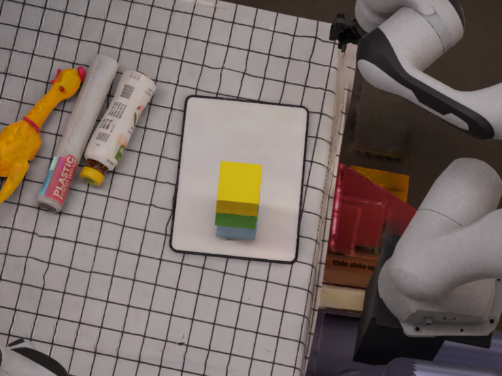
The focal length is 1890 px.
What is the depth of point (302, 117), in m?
3.443
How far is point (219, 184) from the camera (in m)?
3.173
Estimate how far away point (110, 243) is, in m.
3.349
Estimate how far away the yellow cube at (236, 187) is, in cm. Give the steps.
True span ≈ 7.0 cm
Edge pixels: (218, 186), (260, 190)
Span in pixels = √((260 - 218)² + (190 - 186)²) = 42 px
Depth = focal length × true span / span in pixels = 1890 × 7.0 / 42 = 315.0 cm
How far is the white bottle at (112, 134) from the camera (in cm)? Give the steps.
True span ≈ 19.7 cm
Edge pixels: (95, 169), (143, 73)
Span in pixels = √((143 - 95)² + (169 - 73)²) = 107 px
Depth = focal length × true span / span in pixels = 1890 × 19.7 / 107 = 348.0 cm
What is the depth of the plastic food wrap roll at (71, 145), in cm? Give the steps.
True span ≈ 30.1 cm
Edge pixels: (46, 209), (107, 56)
Span in pixels = √((107 - 46)² + (209 - 56)²) = 165 px
Depth = focal length × true span / span in pixels = 1890 × 30.1 / 165 = 344.8 cm
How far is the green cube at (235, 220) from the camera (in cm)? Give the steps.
True span ≈ 7.5 cm
Edge pixels: (215, 220), (256, 220)
Span in pixels = 256 - 215 = 41 px
Depth = focal length × true span / span in pixels = 1890 × 7.5 / 41 = 345.7 cm
